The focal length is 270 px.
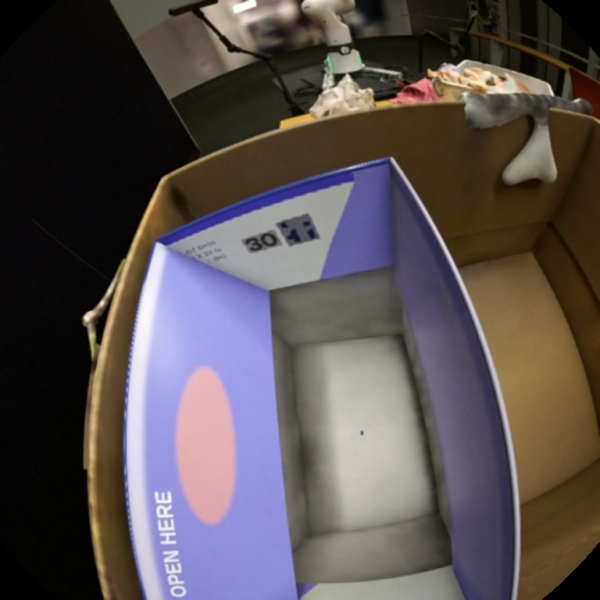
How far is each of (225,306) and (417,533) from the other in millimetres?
282

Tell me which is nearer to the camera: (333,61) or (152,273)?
(152,273)

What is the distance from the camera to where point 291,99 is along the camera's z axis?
83.7cm

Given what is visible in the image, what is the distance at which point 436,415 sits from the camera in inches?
4.98

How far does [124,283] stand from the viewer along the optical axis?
136 millimetres

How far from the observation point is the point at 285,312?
0.27 m

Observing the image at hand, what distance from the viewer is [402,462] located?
0.25 m

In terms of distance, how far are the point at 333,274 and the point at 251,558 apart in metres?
0.19

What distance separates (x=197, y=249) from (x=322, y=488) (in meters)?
0.29

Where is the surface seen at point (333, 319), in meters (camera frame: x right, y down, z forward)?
(0.035, 0.020, 0.282)

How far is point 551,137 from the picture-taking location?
146 millimetres

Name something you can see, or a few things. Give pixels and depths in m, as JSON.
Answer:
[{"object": "grey-white cloth", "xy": [484, 115], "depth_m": 0.142}]

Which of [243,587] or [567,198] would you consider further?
[567,198]

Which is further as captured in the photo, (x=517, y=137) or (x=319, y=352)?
(x=319, y=352)

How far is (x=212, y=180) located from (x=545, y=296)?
0.47 meters

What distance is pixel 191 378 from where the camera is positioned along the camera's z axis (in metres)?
0.14

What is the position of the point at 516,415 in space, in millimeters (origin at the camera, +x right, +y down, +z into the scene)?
(271, 144, 232)

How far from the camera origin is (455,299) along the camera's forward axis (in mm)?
80
